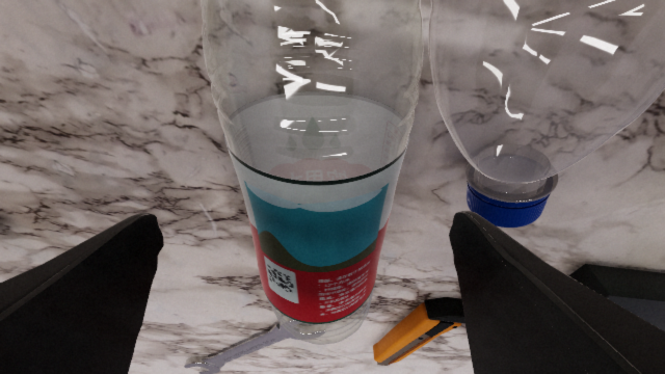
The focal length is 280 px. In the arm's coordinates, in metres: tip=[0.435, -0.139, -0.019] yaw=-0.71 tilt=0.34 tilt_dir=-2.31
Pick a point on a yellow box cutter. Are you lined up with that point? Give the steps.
Yellow box cutter: at (421, 325)
Going straight down, the gripper lands at: (312, 235)
Gap right in the picture: about 0.084 m
Gap up in the picture: about -0.179 m
Picture right, in the arm's axes = (cos(yaw), sin(yaw)) = (cos(-0.71), sin(-0.71)) = (0.758, -0.652)
Picture up, in the arm's axes = (-sin(yaw), cos(yaw)) = (0.652, 0.758)
Move = gap right * picture right + gap up * picture up = 0.084 * (0.758, -0.652) + (-0.179) * (0.652, 0.758) = (-0.053, -0.190) m
Goal = tip + move = (0.435, -0.139) + (-0.053, -0.190) = (0.382, -0.329) m
Distance to move = sqrt((-0.053)^2 + (-0.190)^2) = 0.197 m
Lined up (within 0.02 m)? 0.197 >= 0.02, so no
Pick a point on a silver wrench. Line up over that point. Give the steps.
Silver wrench: at (281, 334)
Going straight down, the gripper lands at: (312, 235)
Gap right in the picture: about -0.047 m
Gap up in the picture: about -0.223 m
Picture right, in the arm's axes = (cos(yaw), sin(yaw)) = (cos(-0.71), sin(-0.71)) = (0.758, -0.652)
Picture up, in the arm's axes = (-sin(yaw), cos(yaw)) = (0.652, 0.758)
Move = gap right * picture right + gap up * picture up = -0.047 * (0.758, -0.652) + (-0.223) * (0.652, 0.758) = (-0.181, -0.138) m
Goal = tip + move = (0.435, -0.139) + (-0.181, -0.138) = (0.254, -0.277) m
Distance to move = sqrt((-0.181)^2 + (-0.138)^2) = 0.228 m
Lined up before the move (within 0.02 m)? 0.228 >= 0.02, so no
